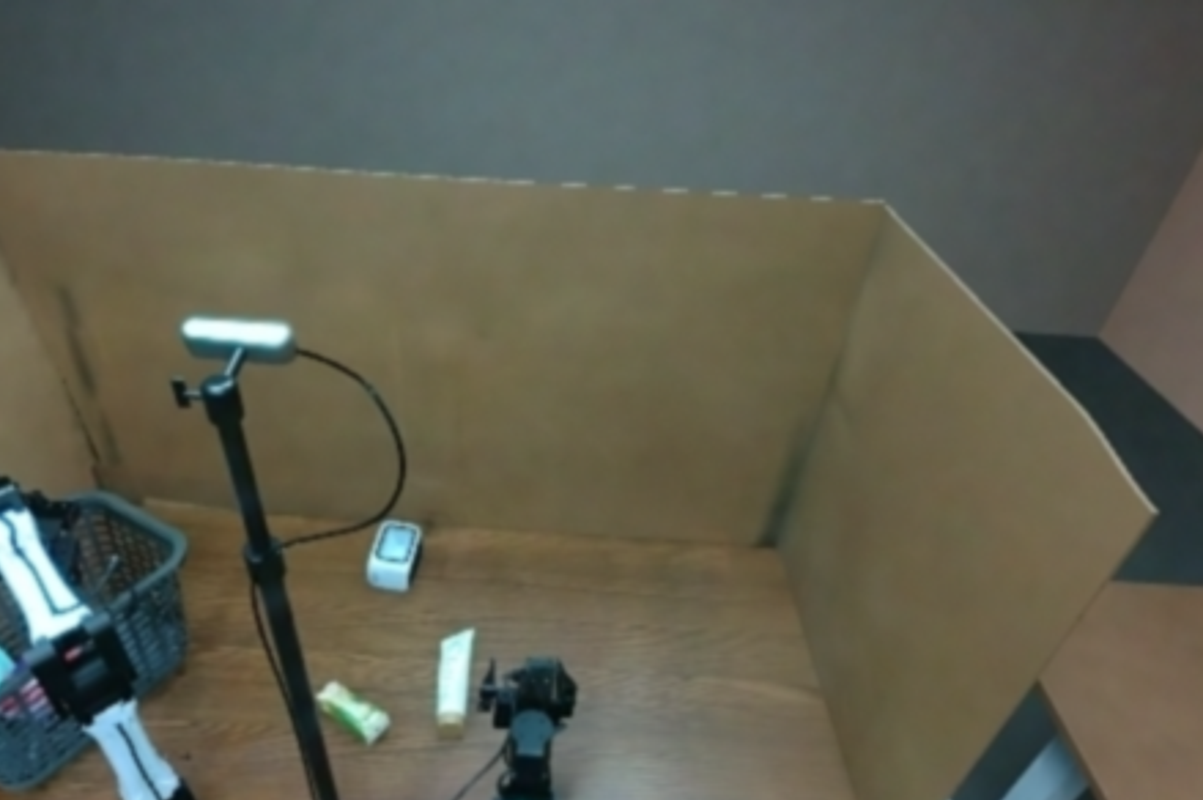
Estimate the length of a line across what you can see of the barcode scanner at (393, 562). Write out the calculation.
Actual size ≈ 14.2 cm
Endpoints: (385, 588), (406, 523)
Size in the image = √((406 − 385)² + (588 − 523)²) = 68 px
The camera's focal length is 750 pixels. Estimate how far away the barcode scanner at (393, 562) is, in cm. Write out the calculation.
Distance = focal length × actual size ÷ size in the image = 750 × 14.2 ÷ 68 = 156.6 cm
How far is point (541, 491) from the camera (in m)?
1.670
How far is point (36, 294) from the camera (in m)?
1.415
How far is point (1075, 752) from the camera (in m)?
1.381
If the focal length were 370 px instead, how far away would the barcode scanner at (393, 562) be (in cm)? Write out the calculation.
Distance = focal length × actual size ÷ size in the image = 370 × 14.2 ÷ 68 = 77.3 cm
